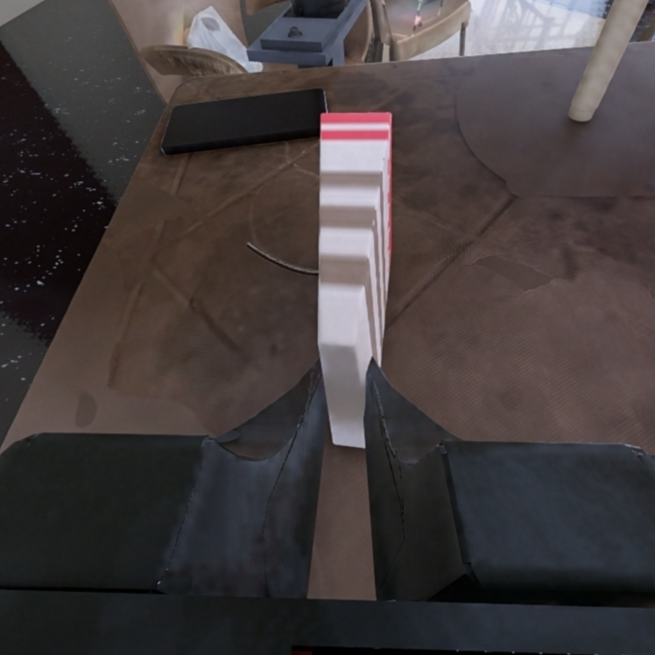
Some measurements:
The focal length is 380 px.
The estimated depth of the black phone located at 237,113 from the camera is 0.337m.
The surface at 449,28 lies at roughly 1.053m from the camera.
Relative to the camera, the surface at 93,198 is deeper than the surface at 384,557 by 1.252m.
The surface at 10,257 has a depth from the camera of 1.229m.
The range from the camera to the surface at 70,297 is 1.120m.
